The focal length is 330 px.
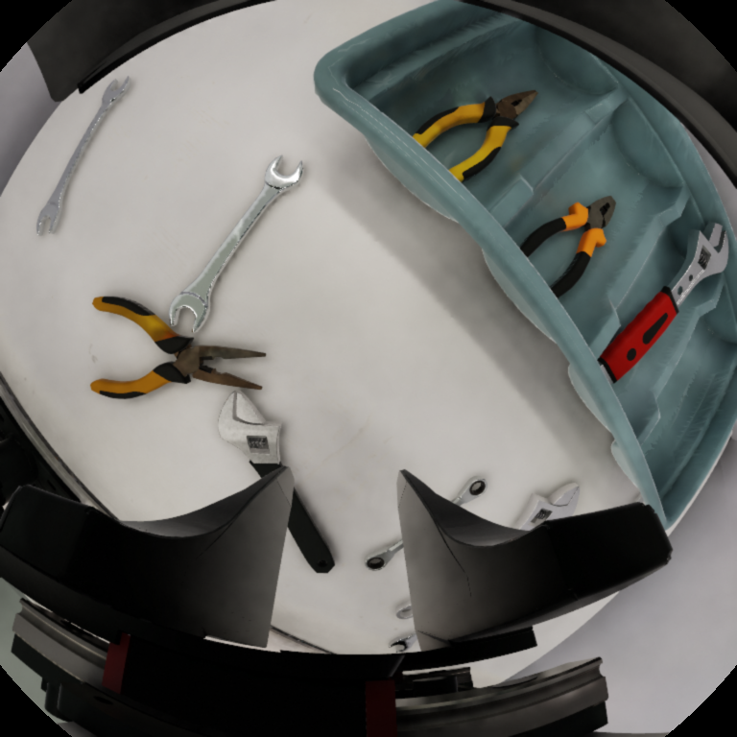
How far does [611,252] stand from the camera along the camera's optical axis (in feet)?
0.741

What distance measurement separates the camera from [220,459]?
250 mm

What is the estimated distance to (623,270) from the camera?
213mm

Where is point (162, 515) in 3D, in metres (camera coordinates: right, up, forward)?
(-0.204, -0.146, 0.255)

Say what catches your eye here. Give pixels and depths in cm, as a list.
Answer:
- yellow long nose pliers (157, 329): 21.2 cm
- silver open end wrench (204, 285): 21.7 cm
- adjustable wrench (233, 415): 23.5 cm

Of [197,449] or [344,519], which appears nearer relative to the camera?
[197,449]

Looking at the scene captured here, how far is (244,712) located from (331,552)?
293 mm

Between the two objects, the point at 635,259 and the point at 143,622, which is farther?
the point at 635,259

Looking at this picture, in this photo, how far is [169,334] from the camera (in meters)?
0.215

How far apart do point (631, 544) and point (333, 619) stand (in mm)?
389

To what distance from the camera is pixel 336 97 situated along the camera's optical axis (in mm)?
126

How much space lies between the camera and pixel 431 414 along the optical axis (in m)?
0.260

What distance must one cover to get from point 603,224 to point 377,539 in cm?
36.7

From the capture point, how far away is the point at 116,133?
184 mm

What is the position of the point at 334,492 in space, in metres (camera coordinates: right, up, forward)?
(-0.029, -0.107, 0.265)

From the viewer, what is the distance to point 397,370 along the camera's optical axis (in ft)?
0.822
